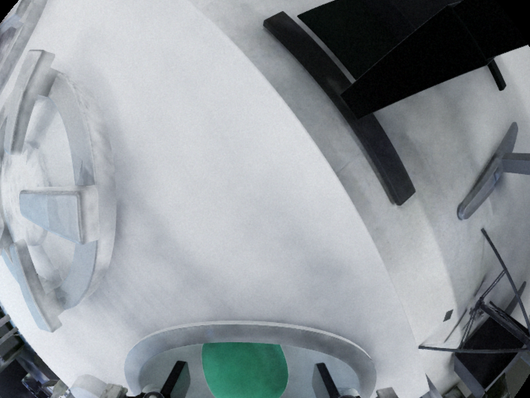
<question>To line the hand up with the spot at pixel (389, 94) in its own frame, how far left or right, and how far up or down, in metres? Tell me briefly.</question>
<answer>Shift 0.234 m right and 0.314 m up.</answer>
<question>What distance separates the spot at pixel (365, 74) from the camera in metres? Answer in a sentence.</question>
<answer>The camera is separated from the spot at pixel (365, 74) by 0.310 m.</answer>
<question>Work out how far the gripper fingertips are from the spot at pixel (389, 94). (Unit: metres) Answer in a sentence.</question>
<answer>The distance separating the spot at pixel (389, 94) from the fingertips is 0.421 m.</answer>
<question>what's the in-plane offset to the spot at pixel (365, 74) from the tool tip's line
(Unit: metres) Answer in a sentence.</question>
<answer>In the wrist camera view, aligning the jaws with the spot at pixel (365, 74) takes a move of 0.202 m right and 0.362 m up.</answer>
